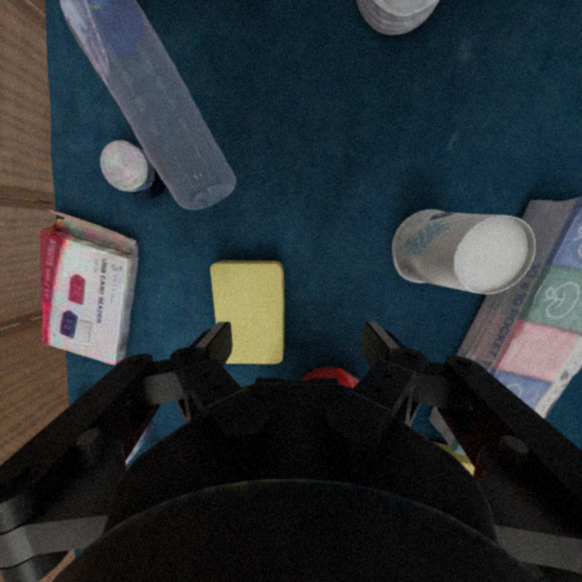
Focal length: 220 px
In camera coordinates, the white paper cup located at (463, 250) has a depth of 6.1 inches.
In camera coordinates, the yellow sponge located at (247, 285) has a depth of 8.7 inches.
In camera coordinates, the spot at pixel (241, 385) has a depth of 11.2 inches.
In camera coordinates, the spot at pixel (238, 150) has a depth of 8.5 inches.
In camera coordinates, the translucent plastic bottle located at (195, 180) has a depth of 6.7 inches.
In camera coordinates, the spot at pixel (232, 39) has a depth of 7.6 inches.
